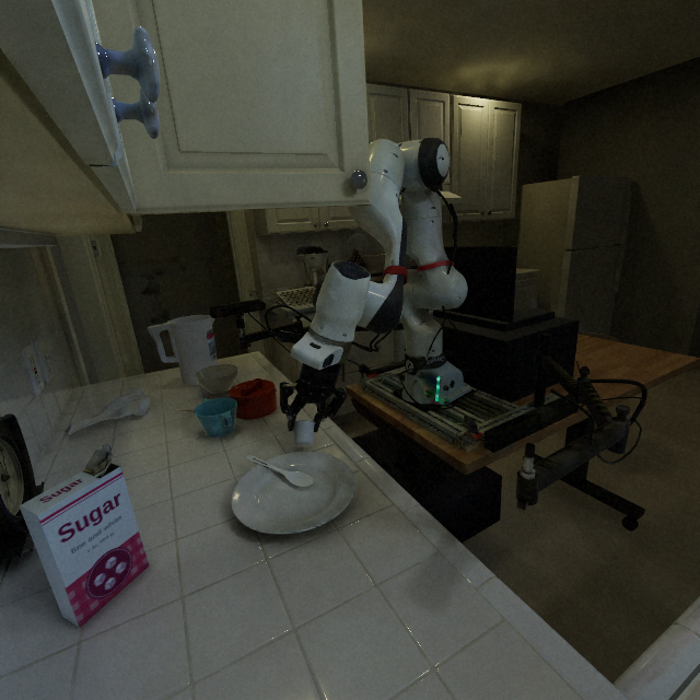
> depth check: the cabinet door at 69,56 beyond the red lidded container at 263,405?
No.
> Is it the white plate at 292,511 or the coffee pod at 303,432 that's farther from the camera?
The coffee pod.
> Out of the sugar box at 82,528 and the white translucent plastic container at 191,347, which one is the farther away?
The white translucent plastic container.
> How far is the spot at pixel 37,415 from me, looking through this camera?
876 millimeters.
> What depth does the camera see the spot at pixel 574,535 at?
1687 millimeters.
